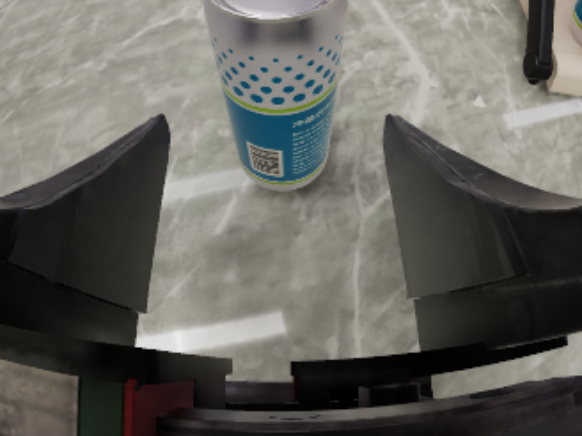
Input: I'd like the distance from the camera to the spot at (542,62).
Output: Relative to the camera, the spot at (542,62) sits at a depth of 24.5 centimetres.
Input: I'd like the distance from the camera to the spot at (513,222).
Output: Relative to the camera, the spot at (513,222) sits at a depth of 6.3 centimetres.
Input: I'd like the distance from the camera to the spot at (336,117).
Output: Relative to the camera, the spot at (336,117) sits at a depth of 25.8 centimetres.
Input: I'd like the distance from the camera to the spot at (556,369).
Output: Relative to the camera, the spot at (556,369) sits at a depth of 19.9 centimetres.
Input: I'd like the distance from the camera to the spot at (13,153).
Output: Relative to the camera, the spot at (13,153) sits at a depth of 25.1 centimetres.
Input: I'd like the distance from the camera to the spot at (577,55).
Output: Relative to the camera, the spot at (577,55) sits at a depth of 24.5 centimetres.
